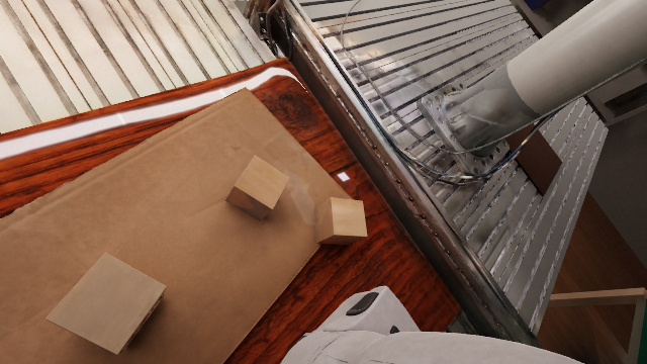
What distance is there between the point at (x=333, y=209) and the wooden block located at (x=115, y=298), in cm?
28.5 cm
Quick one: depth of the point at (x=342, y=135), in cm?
63.7 cm
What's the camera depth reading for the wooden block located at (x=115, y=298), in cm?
24.9 cm
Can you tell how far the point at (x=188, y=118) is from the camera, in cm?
46.9 cm
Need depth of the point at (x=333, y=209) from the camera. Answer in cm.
45.9 cm
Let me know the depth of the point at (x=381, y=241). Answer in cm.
56.2 cm
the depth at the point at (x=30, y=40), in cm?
42.4 cm
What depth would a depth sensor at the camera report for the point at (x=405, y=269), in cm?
56.3 cm
